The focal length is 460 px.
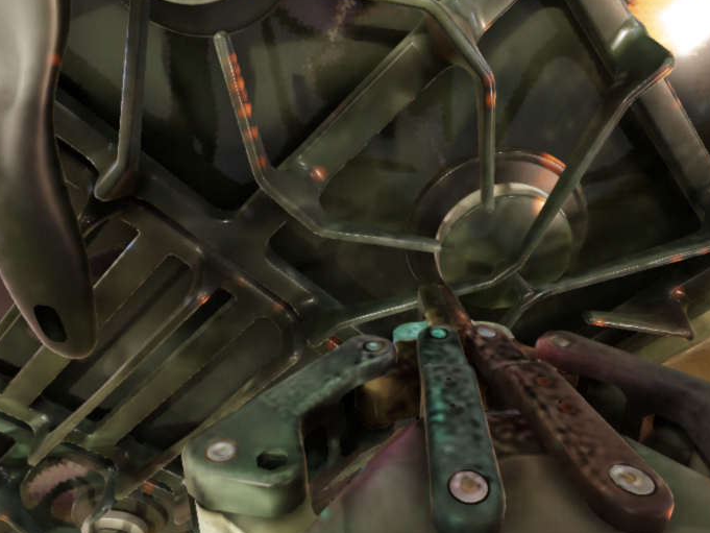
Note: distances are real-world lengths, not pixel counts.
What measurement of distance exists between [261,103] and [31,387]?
24.9 centimetres

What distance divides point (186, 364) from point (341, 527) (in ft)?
0.857

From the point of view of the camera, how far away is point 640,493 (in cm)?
6.8

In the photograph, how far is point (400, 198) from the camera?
0.273 m

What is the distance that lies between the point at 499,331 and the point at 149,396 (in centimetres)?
27.9

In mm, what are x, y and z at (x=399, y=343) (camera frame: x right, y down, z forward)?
(13, 22, 131)

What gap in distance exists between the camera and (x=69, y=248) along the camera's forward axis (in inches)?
6.58

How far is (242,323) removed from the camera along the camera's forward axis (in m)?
0.289

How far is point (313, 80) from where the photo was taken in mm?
237

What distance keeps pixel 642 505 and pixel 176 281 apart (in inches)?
11.29

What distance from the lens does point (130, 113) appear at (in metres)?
0.190

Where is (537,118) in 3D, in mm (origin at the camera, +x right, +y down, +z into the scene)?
(100, -81, 248)

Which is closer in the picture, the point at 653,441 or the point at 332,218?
the point at 653,441

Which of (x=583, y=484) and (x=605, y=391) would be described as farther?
(x=605, y=391)

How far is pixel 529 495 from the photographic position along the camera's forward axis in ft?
0.248

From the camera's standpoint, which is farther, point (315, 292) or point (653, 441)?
point (315, 292)

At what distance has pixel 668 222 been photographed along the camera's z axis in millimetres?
283

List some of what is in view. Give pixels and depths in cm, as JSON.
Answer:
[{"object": "black stove grate", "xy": [114, 153], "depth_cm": 22.6}]
